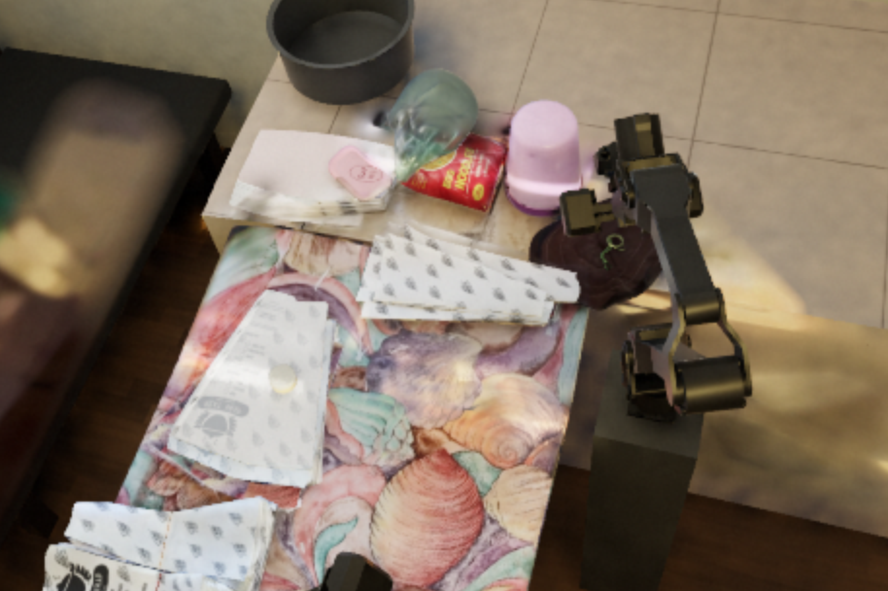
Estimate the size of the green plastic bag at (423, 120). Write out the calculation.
True span ≈ 15.9 cm
Opposite edges: (394, 139), (471, 90)
Span in the image = √((471 − 394)² + (139 − 90)²) = 91 px
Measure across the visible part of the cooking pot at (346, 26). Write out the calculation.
True span ≈ 25.1 cm
Opposite edges: (268, 34), (413, 34)
Span in the image = 413 − 268 = 145 px
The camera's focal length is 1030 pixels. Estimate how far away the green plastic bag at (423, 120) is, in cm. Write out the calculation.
Depth = focal length × true span ÷ span in the image = 1030 × 15.9 ÷ 91 = 180.0 cm
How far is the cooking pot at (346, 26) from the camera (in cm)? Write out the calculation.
Depth = focal length × true span ÷ span in the image = 1030 × 25.1 ÷ 145 = 178.3 cm
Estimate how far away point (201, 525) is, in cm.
139.5
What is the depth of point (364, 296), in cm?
158.0
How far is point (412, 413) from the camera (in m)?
1.475
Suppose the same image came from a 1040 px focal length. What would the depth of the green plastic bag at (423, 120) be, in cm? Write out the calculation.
Depth = focal length × true span ÷ span in the image = 1040 × 15.9 ÷ 91 = 181.7 cm
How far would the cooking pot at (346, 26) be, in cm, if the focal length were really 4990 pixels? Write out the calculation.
Depth = focal length × true span ÷ span in the image = 4990 × 25.1 ÷ 145 = 863.8 cm
